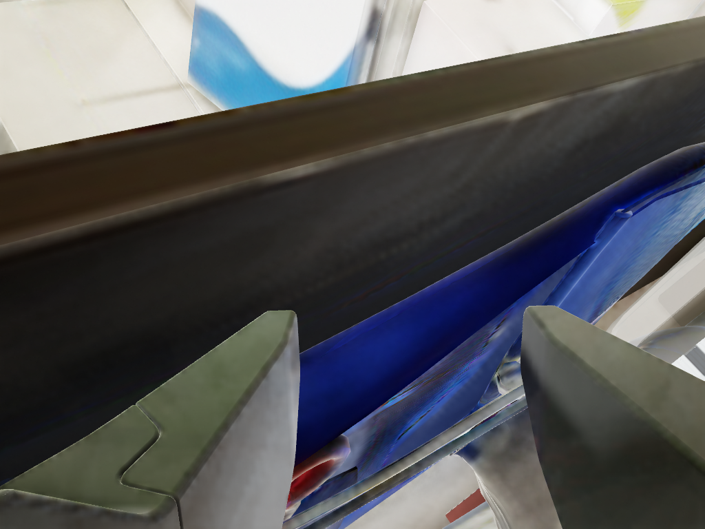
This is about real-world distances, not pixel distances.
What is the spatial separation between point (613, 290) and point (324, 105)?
0.139m

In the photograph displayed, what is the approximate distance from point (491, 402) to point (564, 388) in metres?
0.102

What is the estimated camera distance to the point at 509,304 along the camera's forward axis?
0.183m

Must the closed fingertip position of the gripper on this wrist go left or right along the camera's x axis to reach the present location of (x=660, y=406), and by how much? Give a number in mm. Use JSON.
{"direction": "right", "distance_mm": 20}

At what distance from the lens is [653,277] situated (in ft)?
2.006

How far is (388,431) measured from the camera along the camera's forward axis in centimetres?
31.3

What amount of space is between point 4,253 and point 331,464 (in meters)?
0.095

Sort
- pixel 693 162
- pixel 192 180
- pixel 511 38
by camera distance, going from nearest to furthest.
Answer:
pixel 192 180
pixel 693 162
pixel 511 38

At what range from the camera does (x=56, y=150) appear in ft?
0.383

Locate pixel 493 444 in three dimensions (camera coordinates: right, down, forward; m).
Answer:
(0.049, 0.063, 0.276)

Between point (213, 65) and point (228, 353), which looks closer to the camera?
point (228, 353)

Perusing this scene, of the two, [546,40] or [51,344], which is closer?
[51,344]

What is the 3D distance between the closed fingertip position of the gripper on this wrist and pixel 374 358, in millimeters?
56

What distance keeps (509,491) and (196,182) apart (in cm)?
19.7

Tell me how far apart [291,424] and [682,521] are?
48mm

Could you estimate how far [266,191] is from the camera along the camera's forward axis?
134 mm

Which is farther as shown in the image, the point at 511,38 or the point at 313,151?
the point at 511,38

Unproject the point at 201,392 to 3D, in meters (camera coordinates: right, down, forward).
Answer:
(-0.015, 0.013, 0.079)

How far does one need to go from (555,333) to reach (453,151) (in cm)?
8.1

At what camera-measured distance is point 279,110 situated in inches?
5.53

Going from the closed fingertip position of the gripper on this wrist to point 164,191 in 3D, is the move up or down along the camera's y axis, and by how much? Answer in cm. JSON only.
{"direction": "up", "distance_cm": 2.2}

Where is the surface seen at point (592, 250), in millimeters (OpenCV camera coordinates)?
(60, -4, 195)

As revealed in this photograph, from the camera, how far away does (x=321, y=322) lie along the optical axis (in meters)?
0.218

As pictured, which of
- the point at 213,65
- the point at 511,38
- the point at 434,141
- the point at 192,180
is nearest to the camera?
the point at 192,180

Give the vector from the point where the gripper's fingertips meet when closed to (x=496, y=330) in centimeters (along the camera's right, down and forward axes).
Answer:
(3.9, 1.0, 14.3)

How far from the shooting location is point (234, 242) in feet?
0.471

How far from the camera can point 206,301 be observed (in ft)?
0.521
